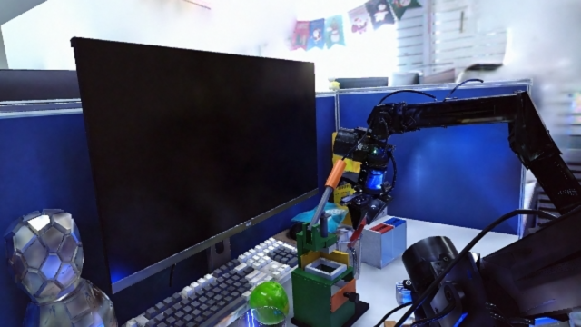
what's the real distance the black computer monitor at (197, 160) to the green press machine at (330, 282)
(in millimeters) 324 mm
what is distance of the black computer monitor at (197, 160) to the camera
(in millimeters) 639 mm
How much farther away does the surface at (488, 133) sit than the green press machine at (330, 282)? (in millimeters) 412 mm
Work out how far the surface at (98, 134) is from the camera's viewpoint. (in millimeters) 490 mm
